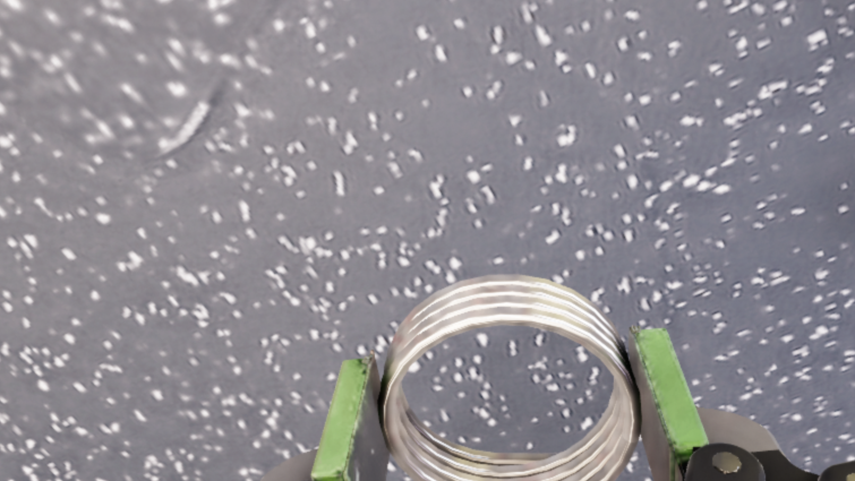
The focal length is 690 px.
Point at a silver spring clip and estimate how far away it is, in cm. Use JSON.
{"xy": [412, 443], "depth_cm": 16.3}
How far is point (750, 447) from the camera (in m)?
0.120
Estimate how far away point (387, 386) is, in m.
0.148
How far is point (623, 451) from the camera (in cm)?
15.2
